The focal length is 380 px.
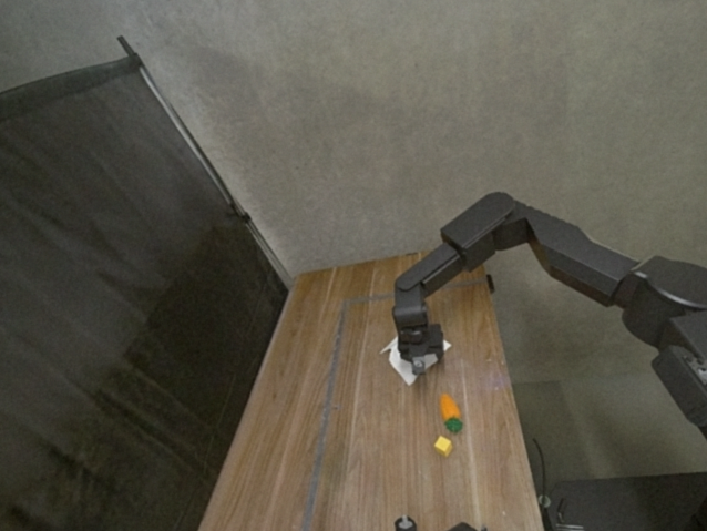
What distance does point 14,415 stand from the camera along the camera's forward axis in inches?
22.06

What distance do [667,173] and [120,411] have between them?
157.9 cm

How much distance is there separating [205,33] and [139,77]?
235mm

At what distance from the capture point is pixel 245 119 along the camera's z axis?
1.232 meters

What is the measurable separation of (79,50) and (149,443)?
1.157 metres

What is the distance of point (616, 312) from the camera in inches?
58.29

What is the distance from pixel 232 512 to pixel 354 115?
3.654ft

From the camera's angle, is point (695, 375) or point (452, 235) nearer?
point (695, 375)

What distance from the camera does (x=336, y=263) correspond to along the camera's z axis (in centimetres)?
152.4

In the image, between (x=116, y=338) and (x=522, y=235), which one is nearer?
(x=116, y=338)

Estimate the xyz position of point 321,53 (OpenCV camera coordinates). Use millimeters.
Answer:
(-86, -594, 1093)

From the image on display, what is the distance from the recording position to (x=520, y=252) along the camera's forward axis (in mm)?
1380

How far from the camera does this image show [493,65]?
3.443ft

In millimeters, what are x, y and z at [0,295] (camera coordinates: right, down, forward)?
(-527, 46, 580)

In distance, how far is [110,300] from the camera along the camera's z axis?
75.7cm

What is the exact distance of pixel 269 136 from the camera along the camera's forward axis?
1255mm

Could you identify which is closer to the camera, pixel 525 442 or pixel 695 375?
pixel 695 375

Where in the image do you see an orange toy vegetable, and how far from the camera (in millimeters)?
[449, 410], 843 millimeters
